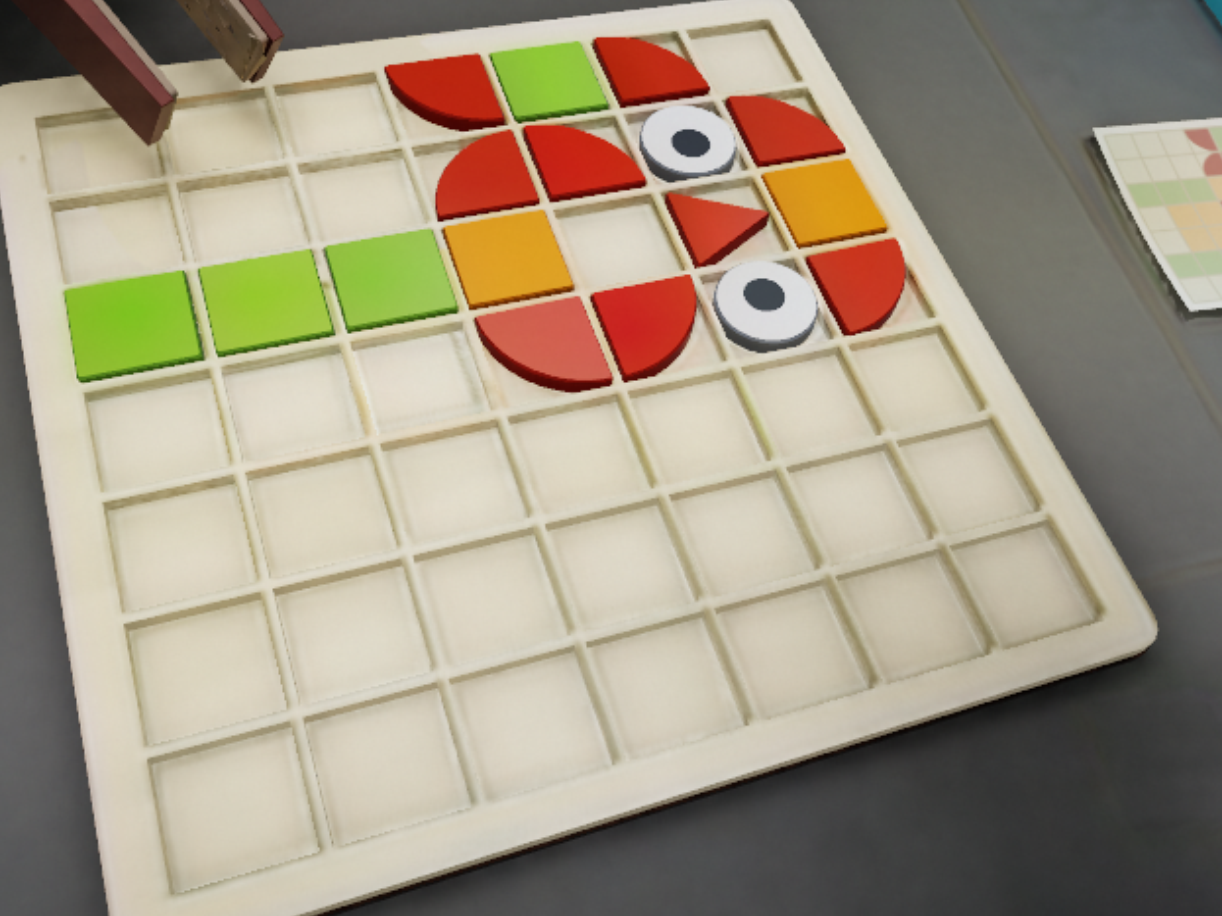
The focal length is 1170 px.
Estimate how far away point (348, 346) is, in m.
0.267
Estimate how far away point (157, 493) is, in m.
0.245
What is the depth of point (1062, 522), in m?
0.268
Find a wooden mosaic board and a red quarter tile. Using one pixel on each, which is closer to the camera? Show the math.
Wooden mosaic board: pixel (697, 624), depth ~ 24.8 cm
Red quarter tile: pixel (556, 152), depth ~ 30.3 cm
Depths: 24.8 < 30.3
Answer: wooden mosaic board
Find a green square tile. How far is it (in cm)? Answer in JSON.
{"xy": [157, 306], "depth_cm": 26.4}
